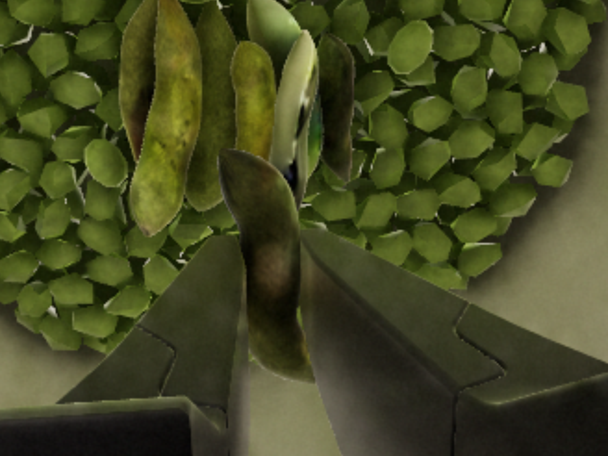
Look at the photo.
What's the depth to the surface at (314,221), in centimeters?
Around 20.6 cm.
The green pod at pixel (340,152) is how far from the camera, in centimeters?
Around 18.2 cm.
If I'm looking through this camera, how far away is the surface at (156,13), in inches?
Around 6.2 in.
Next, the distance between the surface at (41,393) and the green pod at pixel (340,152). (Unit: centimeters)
Around 10.5 cm.
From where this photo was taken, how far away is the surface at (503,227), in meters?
Around 0.217 m.
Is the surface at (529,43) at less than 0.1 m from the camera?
No.
